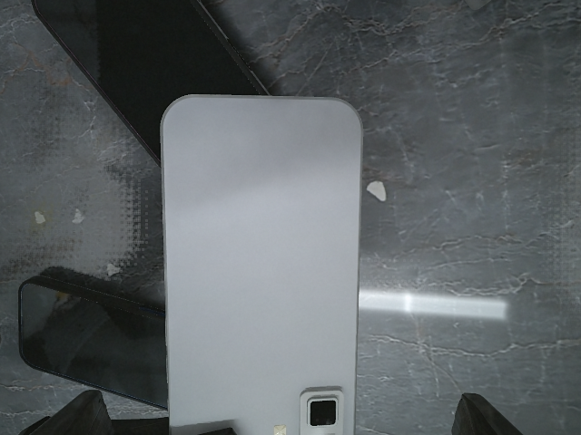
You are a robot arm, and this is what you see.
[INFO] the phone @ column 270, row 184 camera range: 144 millimetres
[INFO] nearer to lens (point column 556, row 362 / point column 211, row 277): point column 211, row 277
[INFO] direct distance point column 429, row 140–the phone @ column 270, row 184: 109 millimetres
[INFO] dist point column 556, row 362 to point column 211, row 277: 212 millimetres
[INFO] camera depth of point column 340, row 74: 212 millimetres
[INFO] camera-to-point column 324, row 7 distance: 204 millimetres
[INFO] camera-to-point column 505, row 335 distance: 239 millimetres
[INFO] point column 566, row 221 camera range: 215 millimetres
